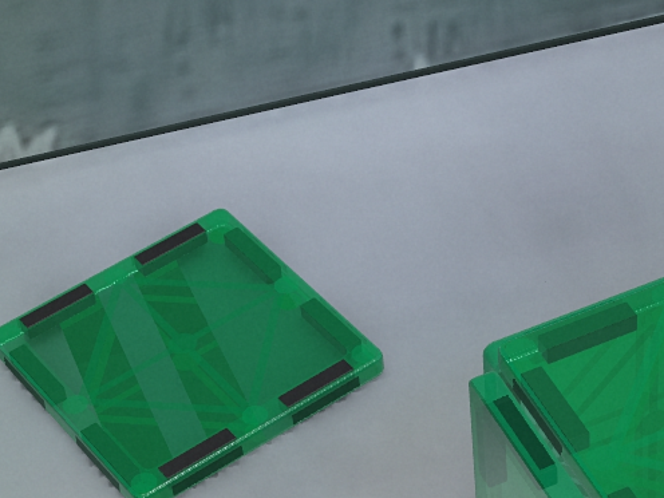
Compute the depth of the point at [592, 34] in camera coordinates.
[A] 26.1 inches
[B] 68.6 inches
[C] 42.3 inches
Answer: A
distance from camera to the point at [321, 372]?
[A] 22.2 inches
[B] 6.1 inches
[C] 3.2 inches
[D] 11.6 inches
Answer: A
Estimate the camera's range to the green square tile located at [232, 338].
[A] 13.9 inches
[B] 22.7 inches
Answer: B
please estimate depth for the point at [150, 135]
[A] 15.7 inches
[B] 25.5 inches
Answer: B
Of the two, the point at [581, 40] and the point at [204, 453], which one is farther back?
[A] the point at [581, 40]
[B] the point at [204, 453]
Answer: A
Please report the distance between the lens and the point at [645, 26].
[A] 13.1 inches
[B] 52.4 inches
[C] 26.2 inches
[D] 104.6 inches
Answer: C
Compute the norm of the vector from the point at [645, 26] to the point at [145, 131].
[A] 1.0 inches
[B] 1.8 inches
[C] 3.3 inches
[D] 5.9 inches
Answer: D
